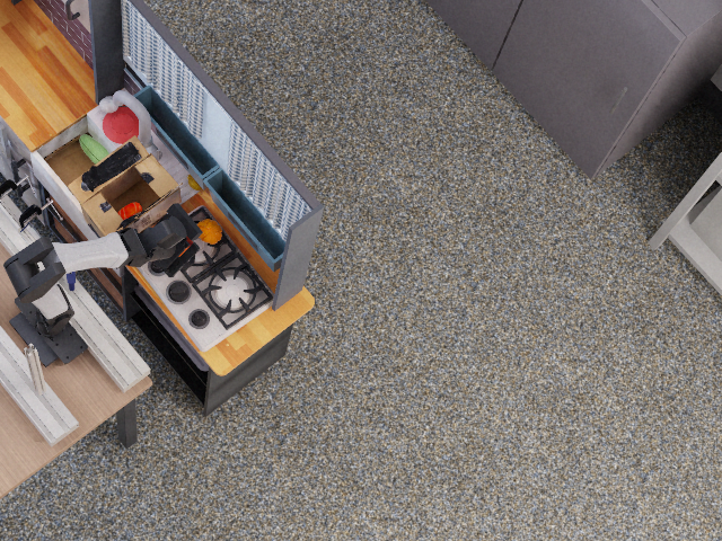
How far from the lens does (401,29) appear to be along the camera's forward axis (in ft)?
15.681

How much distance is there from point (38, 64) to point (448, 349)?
52.99 inches

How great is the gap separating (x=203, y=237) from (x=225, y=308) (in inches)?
6.93

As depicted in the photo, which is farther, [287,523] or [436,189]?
[436,189]

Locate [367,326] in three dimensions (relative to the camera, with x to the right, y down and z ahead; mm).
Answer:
(17, 154, 4458)

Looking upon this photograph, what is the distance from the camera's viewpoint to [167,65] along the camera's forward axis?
359.5 centimetres

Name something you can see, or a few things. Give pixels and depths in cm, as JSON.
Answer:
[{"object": "orange toy pumpkin", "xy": [213, 228], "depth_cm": 384.4}, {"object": "tap spout", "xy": [144, 127], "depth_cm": 380.6}]

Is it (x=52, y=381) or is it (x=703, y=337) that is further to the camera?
(x=703, y=337)

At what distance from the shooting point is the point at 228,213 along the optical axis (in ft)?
12.495

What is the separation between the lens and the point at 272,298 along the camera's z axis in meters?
3.858

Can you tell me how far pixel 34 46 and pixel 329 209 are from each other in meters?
0.979

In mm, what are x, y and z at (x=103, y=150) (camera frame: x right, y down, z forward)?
(-639, -298, 4023)

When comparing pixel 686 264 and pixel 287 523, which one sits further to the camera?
pixel 686 264

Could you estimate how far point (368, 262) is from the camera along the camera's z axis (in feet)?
14.836

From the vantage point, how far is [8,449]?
3.687 meters

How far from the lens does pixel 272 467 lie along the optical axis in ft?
14.091

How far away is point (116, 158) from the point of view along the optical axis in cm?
381.6

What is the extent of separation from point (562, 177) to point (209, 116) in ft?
4.633
